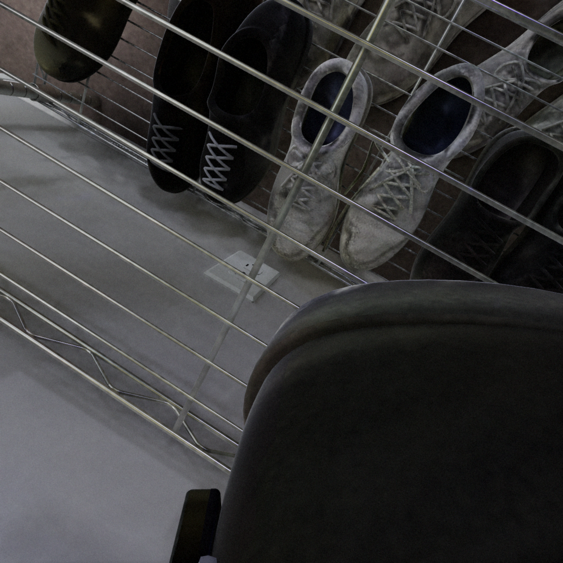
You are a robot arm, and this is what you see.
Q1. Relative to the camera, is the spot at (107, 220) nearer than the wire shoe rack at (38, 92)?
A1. no

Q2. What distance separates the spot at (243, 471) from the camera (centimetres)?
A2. 8.6 cm

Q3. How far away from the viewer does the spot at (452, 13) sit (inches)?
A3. 22.2 in

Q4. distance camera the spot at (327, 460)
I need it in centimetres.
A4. 7.5 cm

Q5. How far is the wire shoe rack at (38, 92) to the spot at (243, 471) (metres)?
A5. 0.231 m

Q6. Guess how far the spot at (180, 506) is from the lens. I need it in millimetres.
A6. 268 mm

